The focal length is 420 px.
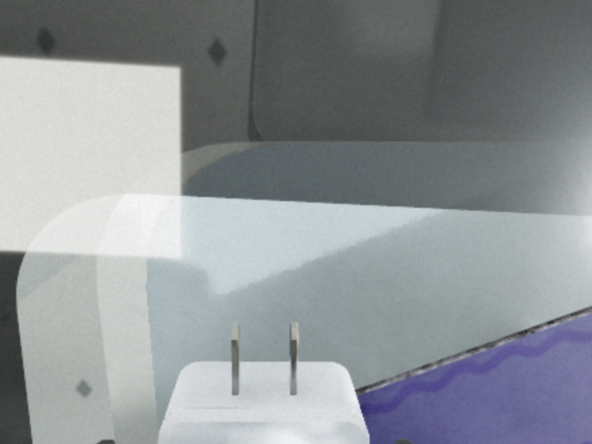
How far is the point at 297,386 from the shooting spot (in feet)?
0.31

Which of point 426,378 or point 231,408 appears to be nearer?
point 231,408

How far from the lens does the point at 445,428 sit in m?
0.11

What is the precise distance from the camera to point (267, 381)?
0.317ft

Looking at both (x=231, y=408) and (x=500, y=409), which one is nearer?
(x=231, y=408)

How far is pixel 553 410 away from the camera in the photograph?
0.12 meters

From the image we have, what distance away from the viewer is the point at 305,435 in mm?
85

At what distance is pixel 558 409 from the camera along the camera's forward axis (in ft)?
0.38

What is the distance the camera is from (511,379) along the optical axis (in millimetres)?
112

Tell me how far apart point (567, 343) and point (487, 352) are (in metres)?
0.02

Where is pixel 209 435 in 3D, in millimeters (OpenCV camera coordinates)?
(-18, 44, 83)

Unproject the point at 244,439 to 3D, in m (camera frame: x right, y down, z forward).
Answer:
(-0.011, 0.045, 0.084)

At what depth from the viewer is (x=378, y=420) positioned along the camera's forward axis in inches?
4.43

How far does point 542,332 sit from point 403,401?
0.04m

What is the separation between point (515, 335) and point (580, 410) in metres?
0.03

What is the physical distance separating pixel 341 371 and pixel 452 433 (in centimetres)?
4.0

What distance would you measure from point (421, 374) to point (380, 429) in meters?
0.02

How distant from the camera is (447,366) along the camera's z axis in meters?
0.11

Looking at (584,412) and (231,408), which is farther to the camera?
(584,412)

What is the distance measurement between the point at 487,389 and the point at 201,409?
0.08 meters

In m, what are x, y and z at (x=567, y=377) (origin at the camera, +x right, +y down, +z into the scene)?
(0.072, 0.042, 0.113)
